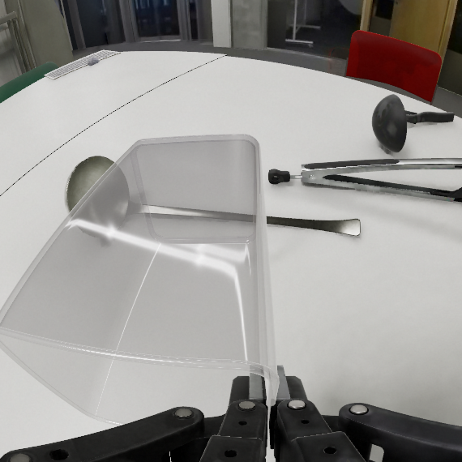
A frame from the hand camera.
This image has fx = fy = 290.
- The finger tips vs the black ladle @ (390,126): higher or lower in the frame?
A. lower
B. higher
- A
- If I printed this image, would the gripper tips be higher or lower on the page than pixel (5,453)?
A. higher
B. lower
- A
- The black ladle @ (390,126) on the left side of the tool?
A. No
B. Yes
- A
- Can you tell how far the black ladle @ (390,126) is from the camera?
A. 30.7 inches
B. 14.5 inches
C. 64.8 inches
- B
